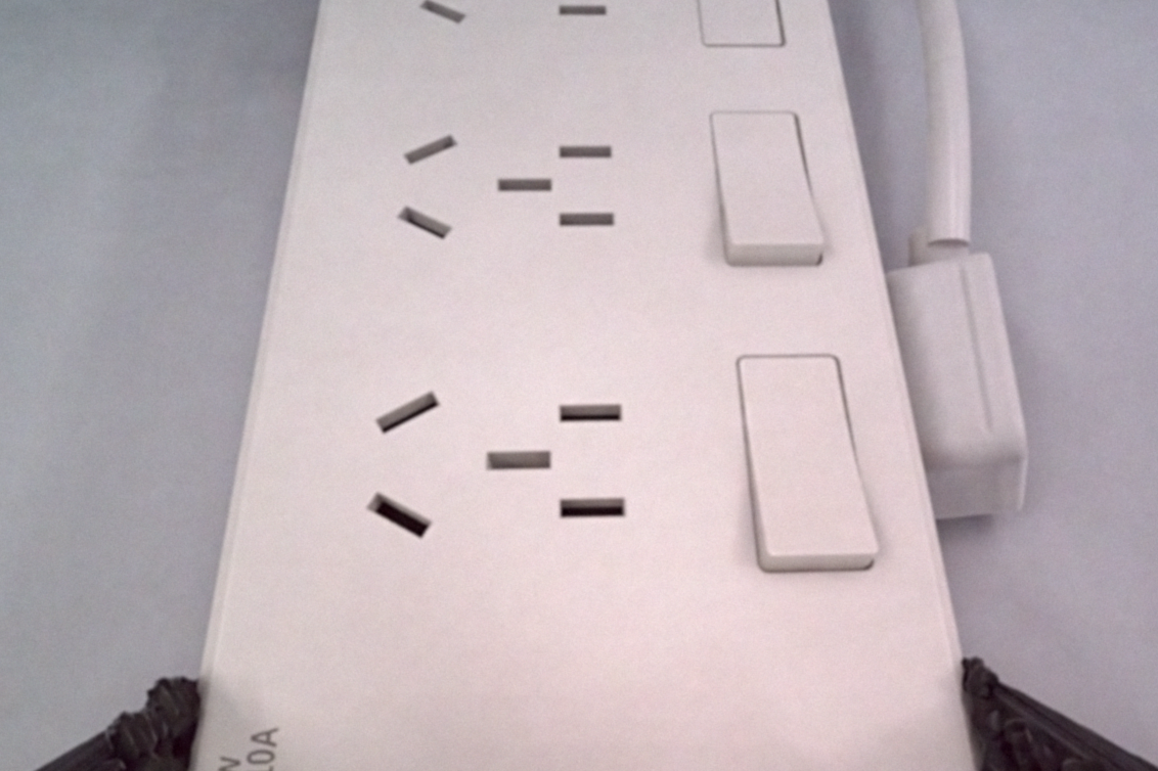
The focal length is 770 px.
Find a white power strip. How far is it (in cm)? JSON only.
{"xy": [530, 319], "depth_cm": 10.3}
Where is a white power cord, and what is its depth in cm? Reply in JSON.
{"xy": [952, 161], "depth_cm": 13.4}
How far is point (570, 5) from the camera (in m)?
0.128
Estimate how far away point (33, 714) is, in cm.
13.0
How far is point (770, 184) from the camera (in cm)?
11.2
